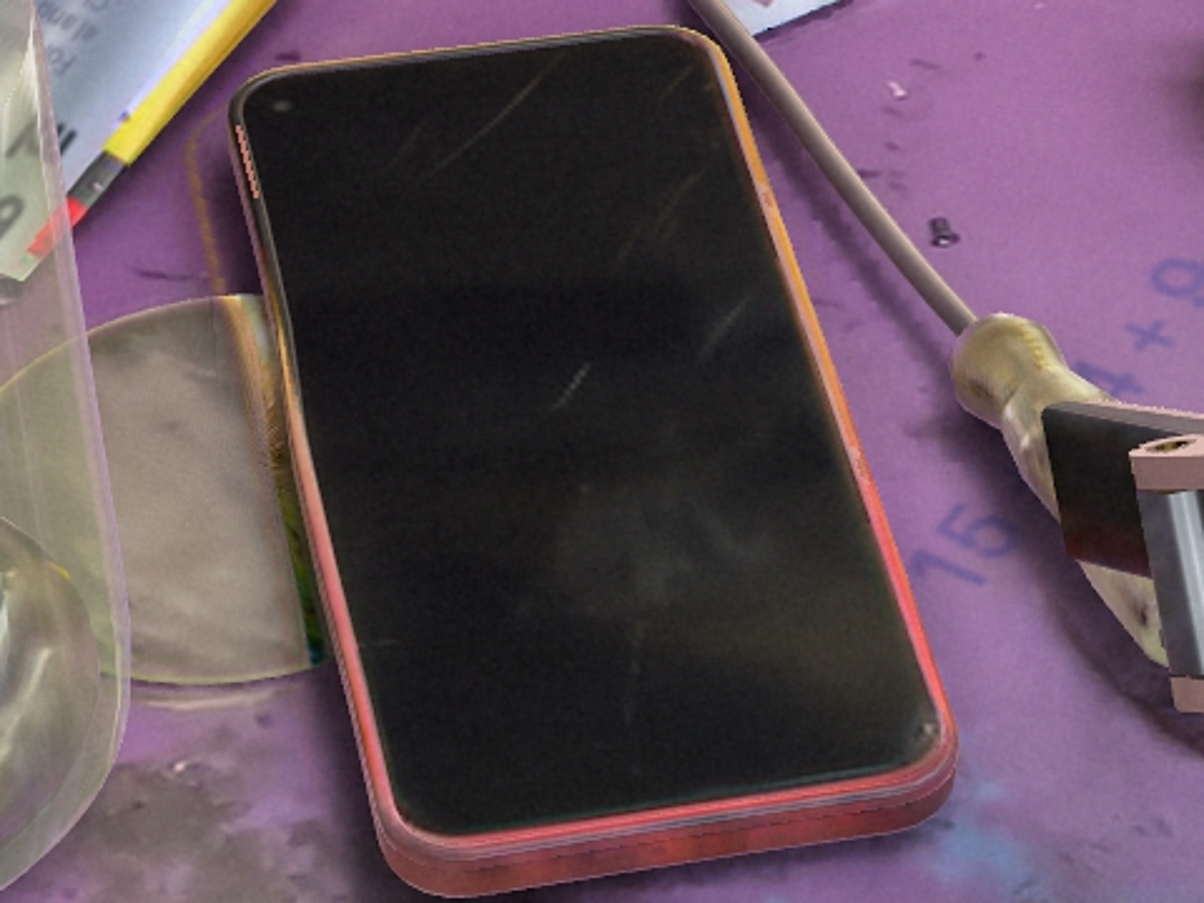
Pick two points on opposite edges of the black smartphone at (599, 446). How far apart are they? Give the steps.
True size ≈ 7.9 cm
Edges: (301, 512), (842, 393)
Apparent size = √((842 - 301)² + (512 - 393)²) = 554 px
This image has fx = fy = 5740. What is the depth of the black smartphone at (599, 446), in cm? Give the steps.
Distance = focal length · true size / apparent size = 5740 · 7.9 / 554 = 81.9 cm
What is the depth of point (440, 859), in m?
0.745
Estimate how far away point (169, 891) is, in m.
0.758
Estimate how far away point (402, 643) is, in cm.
77.4
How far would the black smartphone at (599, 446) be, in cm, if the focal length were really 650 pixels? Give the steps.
Distance = focal length · true size / apparent size = 650 · 7.9 / 554 = 9.3 cm
